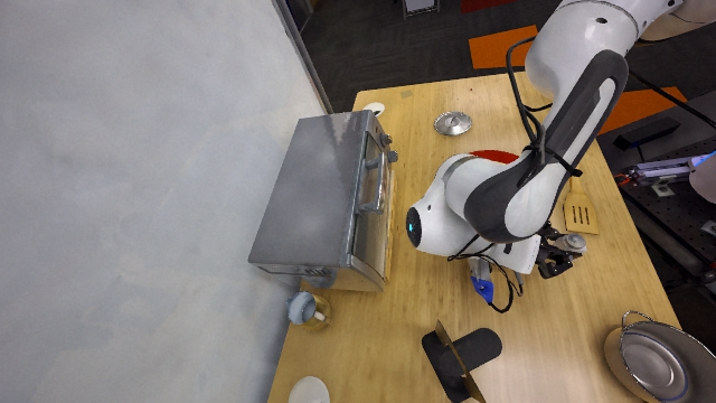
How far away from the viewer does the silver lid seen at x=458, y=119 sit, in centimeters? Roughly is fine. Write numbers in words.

Eighty-two centimetres

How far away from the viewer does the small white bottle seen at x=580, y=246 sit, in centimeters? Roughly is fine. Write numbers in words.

Forty-six centimetres

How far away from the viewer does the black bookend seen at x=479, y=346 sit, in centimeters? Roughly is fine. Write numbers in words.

Forty-eight centimetres

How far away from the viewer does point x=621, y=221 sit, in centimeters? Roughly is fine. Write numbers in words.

Fifty-four centimetres

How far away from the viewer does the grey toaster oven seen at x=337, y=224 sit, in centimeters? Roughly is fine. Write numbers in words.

Forty-three centimetres

